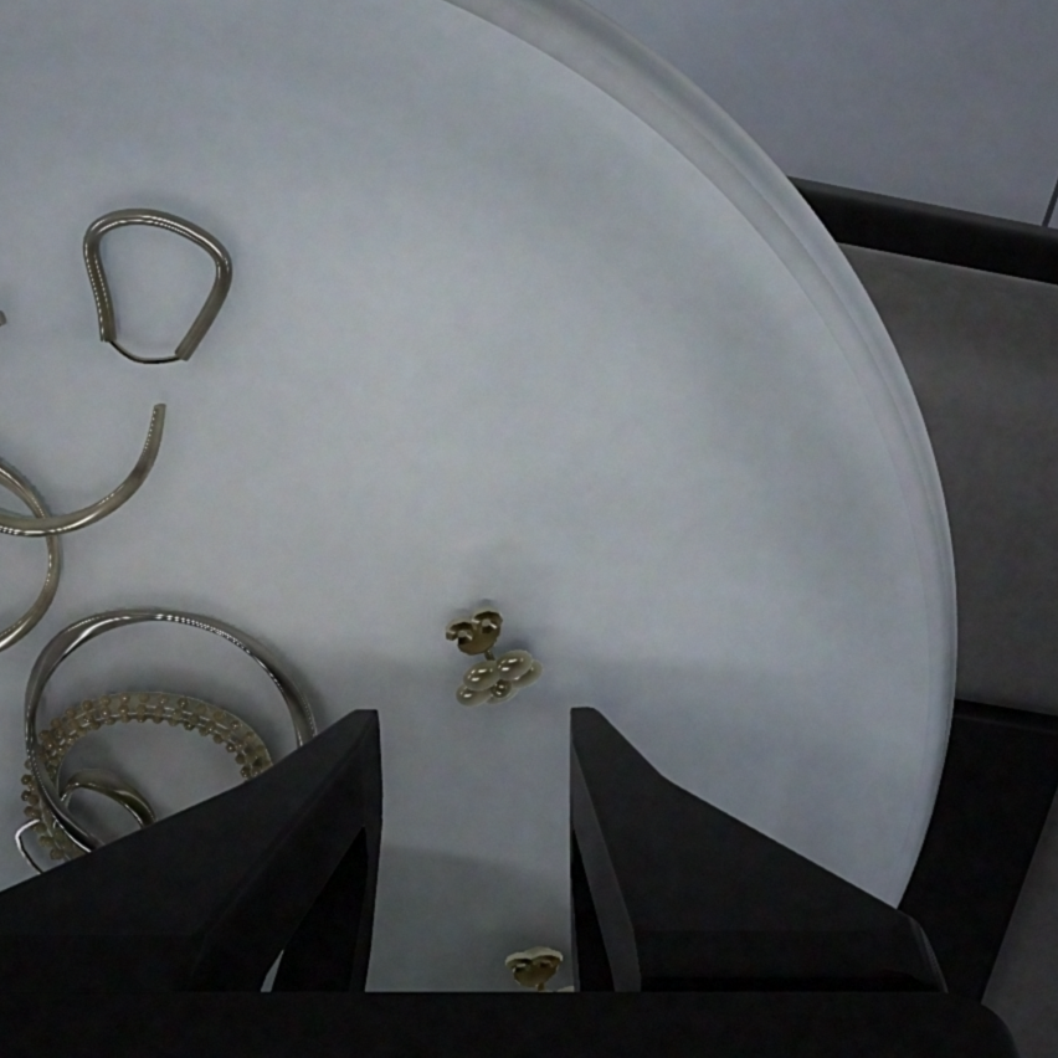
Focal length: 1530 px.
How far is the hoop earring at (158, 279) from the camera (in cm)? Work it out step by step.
Real size ≈ 1.9 cm
Edges: (158, 210), (158, 363)
Size in pixels = 363 − 210 = 153 px
Depth = focal length × real size / size in pixels = 1530 × 1.9 / 153 = 19.0 cm
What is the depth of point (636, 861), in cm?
11.3
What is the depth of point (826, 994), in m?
0.09
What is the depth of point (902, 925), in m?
0.10
